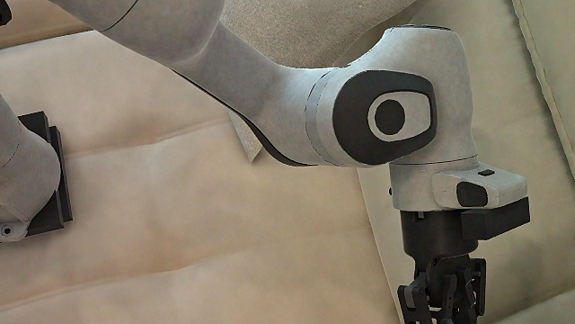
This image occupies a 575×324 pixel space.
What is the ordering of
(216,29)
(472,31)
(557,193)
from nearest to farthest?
(216,29) < (557,193) < (472,31)

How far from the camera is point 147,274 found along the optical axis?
1.48 m

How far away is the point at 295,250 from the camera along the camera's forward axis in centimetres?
147.2

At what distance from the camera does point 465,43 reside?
1297mm

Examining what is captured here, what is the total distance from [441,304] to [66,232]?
63.0 centimetres

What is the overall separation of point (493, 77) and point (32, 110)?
693 millimetres

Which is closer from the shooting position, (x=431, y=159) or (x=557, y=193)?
(x=431, y=159)

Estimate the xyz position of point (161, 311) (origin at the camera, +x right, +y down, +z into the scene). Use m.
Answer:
(-0.170, 0.202, 1.455)

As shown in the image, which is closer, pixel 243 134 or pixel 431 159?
pixel 431 159

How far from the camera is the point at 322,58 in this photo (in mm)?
1391

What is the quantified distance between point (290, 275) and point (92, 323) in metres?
0.27

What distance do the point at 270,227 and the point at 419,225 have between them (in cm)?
46.0

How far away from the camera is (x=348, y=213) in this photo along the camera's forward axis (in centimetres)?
150.6

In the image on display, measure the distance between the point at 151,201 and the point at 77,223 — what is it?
0.11 meters

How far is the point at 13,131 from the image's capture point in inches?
52.43

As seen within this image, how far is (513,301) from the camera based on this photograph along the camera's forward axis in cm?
122.2

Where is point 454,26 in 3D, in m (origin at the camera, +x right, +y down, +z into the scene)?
(0.203, -0.165, 1.314)

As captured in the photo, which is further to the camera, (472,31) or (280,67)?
(472,31)

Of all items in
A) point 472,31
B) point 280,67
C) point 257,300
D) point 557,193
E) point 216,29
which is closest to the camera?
point 216,29

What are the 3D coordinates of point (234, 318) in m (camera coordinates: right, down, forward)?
(-0.070, 0.208, 1.442)

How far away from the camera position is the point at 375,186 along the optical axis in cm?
145.2

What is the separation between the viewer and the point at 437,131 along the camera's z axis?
3.368 ft

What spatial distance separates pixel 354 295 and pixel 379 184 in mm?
155
